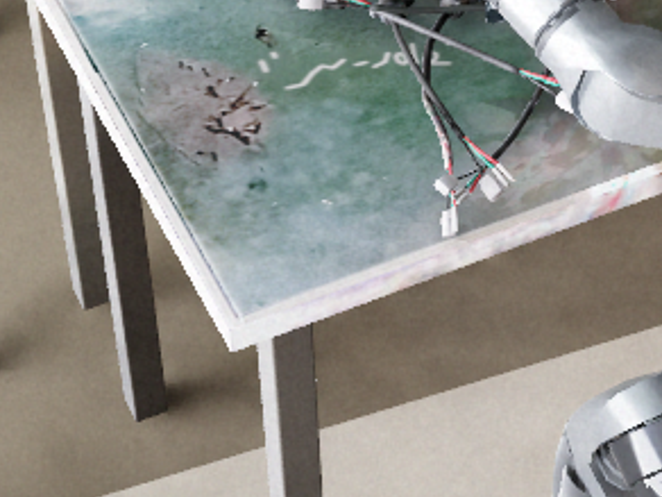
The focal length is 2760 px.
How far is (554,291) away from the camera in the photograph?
3.34 meters

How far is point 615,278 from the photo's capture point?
3351mm

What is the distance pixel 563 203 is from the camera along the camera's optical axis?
234.8 centimetres

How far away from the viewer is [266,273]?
7.579ft

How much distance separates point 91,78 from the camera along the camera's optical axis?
2460 millimetres

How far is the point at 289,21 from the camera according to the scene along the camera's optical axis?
2500 mm

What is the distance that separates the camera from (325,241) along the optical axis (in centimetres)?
233.0

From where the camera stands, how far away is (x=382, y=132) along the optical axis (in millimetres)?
2408

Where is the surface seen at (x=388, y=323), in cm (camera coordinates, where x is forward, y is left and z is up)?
(331.8, -6.9, -9.0)

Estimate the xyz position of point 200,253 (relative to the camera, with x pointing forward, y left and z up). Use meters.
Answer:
(2.325, 0.109, -0.004)

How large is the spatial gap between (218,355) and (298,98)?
2.959 feet

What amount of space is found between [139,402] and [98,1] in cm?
79.5

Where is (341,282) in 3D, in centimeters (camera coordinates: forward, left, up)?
(230.0, -0.9, -2.8)

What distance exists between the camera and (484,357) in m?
3.28
